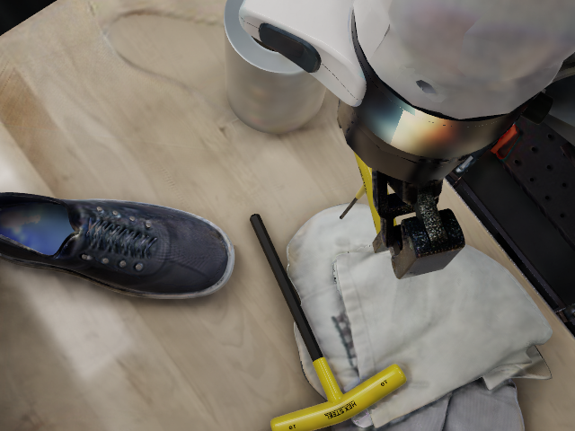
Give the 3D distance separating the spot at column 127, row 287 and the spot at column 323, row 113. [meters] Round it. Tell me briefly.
Close to 0.26 m.
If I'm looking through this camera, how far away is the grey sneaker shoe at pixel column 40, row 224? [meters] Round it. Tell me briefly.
0.88 m.
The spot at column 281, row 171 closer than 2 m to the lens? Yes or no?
Yes
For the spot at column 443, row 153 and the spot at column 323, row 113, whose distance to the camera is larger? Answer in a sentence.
I think the spot at column 323, row 113.
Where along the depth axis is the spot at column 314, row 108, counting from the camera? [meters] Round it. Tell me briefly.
Roughly 0.91 m from the viewpoint.
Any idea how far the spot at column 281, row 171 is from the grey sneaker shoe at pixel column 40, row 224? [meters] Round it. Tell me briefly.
Somewhere around 0.23 m.
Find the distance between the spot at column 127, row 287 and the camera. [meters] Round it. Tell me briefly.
Approximately 0.86 m.
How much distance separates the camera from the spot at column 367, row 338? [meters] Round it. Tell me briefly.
0.86 m from the camera.
